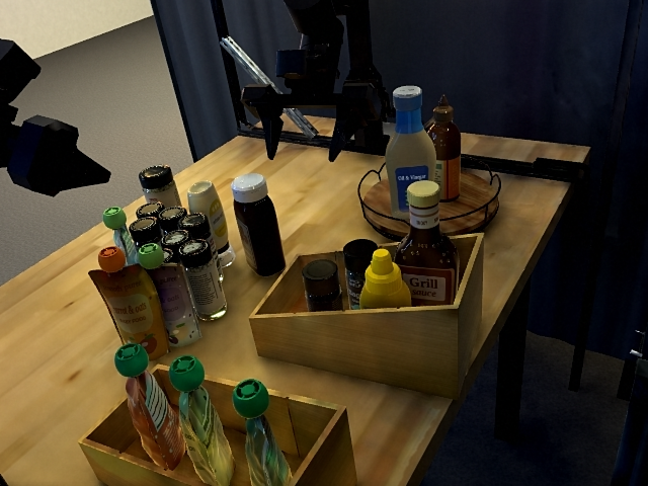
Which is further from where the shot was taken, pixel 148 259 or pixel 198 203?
pixel 198 203

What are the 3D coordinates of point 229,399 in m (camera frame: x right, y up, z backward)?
(-0.102, -0.168, -0.634)

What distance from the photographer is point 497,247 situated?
35.74 inches

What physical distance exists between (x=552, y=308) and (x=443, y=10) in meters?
0.919

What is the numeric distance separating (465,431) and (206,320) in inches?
39.52

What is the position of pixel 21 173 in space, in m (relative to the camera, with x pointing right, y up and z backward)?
(-0.245, 0.056, -0.478)

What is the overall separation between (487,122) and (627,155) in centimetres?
35.5

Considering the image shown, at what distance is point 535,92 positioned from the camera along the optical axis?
58.05 inches

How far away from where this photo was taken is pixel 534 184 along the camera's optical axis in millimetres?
1053

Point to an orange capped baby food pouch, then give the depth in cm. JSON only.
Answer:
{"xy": [135, 298], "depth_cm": 73.9}

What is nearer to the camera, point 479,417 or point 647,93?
point 647,93

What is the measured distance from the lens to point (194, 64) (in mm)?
2142

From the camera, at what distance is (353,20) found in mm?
1075

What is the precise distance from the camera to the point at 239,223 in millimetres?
894

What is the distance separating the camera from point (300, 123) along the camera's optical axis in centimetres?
129.0

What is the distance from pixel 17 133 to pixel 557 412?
1517mm

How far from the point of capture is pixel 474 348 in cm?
73.5

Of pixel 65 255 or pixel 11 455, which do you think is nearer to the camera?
pixel 11 455
